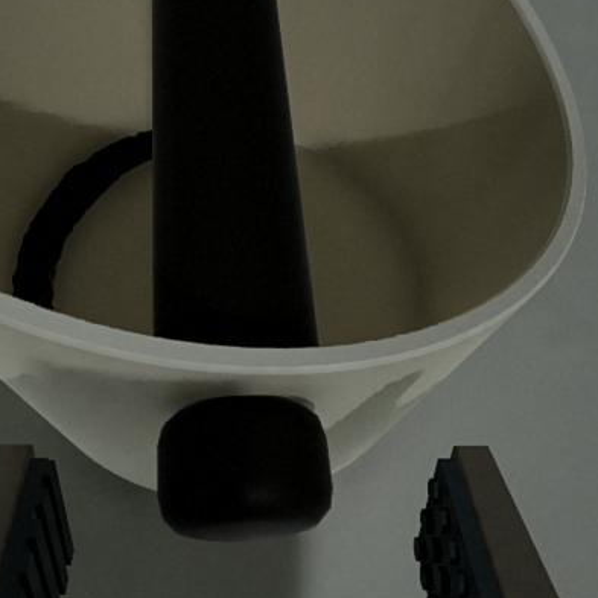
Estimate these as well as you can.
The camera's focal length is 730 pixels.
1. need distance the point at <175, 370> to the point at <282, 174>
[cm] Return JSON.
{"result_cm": 4.3}
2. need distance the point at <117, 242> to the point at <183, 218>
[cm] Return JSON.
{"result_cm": 12.9}
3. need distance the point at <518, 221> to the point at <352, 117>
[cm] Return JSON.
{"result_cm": 8.7}
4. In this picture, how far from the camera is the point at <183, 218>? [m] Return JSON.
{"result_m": 0.110}
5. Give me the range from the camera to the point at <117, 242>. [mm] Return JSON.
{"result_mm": 232}
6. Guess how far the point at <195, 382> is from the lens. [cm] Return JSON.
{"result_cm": 9.2}
